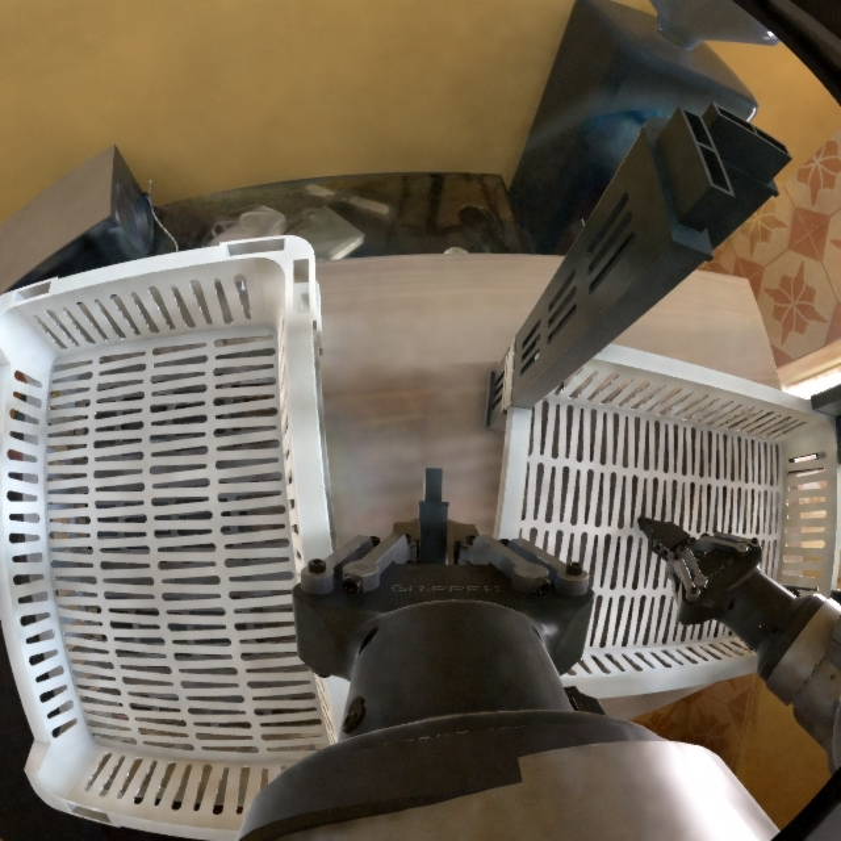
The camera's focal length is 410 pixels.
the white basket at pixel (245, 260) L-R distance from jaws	12.3 cm left
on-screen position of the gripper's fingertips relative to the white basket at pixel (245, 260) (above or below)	below
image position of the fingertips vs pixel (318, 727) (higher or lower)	higher
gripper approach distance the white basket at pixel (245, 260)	2.5 cm
